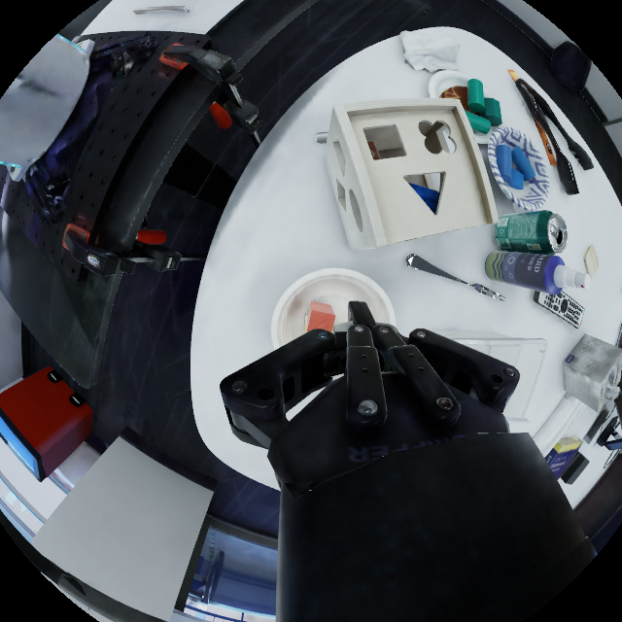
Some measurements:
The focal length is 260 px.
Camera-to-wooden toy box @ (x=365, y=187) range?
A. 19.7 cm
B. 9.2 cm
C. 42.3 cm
A

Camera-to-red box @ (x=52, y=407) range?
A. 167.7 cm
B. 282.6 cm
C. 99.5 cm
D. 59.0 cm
C

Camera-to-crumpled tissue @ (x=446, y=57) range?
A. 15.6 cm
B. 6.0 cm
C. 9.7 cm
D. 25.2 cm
D

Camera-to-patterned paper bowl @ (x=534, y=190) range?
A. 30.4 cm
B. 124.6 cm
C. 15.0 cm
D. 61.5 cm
A

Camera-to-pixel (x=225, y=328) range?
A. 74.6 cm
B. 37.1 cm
B

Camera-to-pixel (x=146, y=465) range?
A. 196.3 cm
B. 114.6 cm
B

